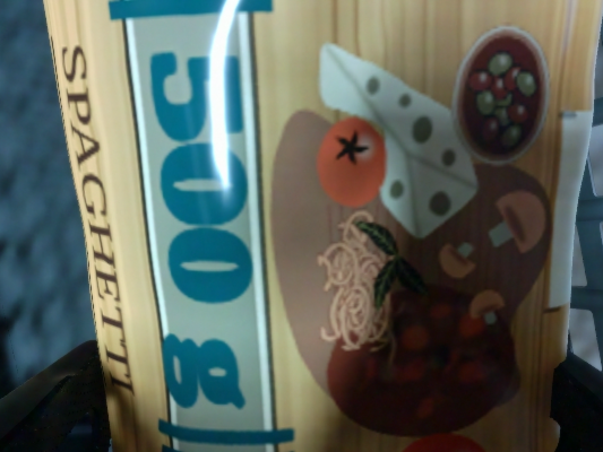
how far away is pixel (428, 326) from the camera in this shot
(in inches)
about 2.8 in
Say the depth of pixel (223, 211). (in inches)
about 2.6 in
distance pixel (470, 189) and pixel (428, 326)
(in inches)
about 0.8 in
